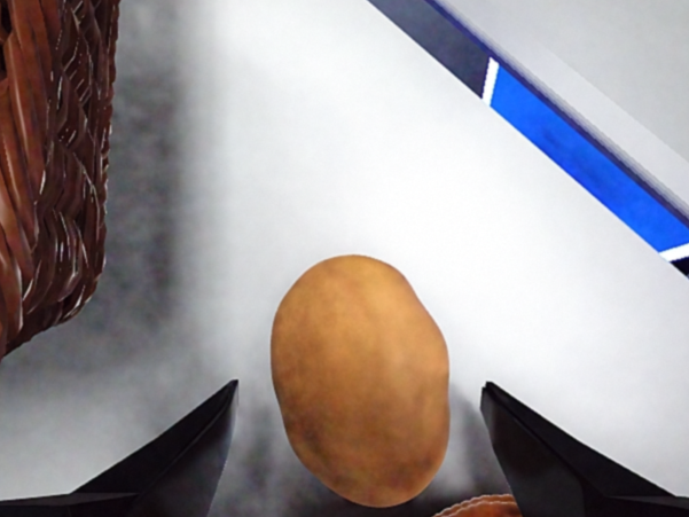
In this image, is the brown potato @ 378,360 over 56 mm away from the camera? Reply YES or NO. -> YES
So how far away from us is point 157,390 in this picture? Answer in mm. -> 199
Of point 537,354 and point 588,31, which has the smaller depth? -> point 537,354
